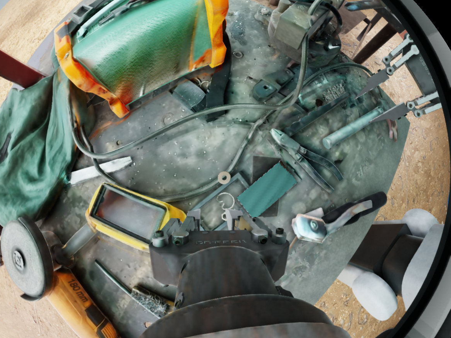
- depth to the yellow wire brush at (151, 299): 36 cm.
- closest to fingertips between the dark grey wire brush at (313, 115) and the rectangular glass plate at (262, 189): The rectangular glass plate.
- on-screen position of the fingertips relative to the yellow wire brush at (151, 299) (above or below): Above.
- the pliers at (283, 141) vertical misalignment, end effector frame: Up: 9 cm.
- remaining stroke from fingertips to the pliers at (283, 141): 12 cm.
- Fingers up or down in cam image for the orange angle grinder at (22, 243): Down.
